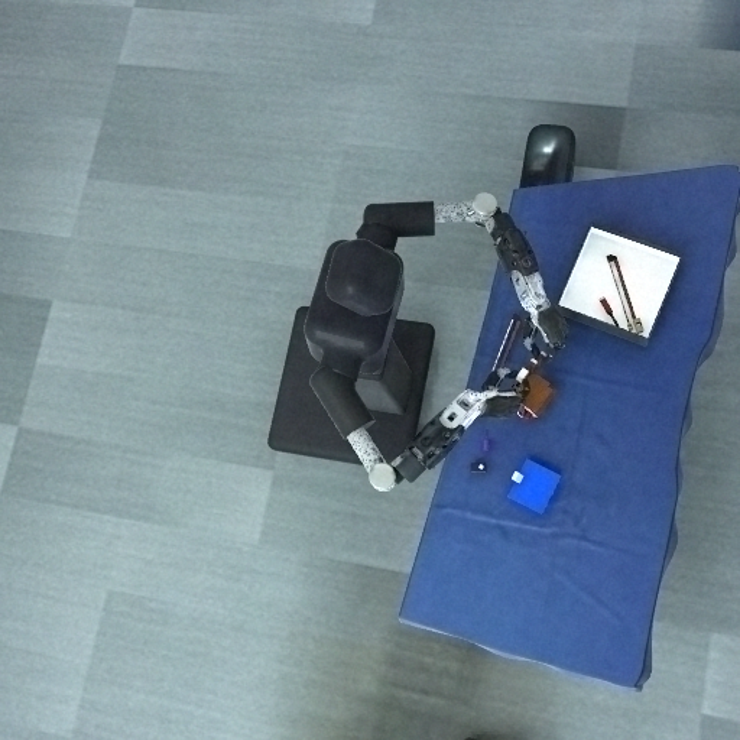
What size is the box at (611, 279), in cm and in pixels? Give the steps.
Actual size ≈ 26.3 cm
Edges: (572, 265), (664, 300)
Apparent size = √((664 − 572)² + (300 − 265)²) = 98 px
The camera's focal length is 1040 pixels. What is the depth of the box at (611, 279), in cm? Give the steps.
Depth = focal length × actual size / apparent size = 1040 × 26.3 / 98 = 279.1 cm
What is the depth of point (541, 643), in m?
2.62
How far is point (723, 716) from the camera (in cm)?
315.7
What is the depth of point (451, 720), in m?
3.30
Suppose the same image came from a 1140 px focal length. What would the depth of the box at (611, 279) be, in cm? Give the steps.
Depth = focal length × actual size / apparent size = 1140 × 26.3 / 98 = 305.9 cm
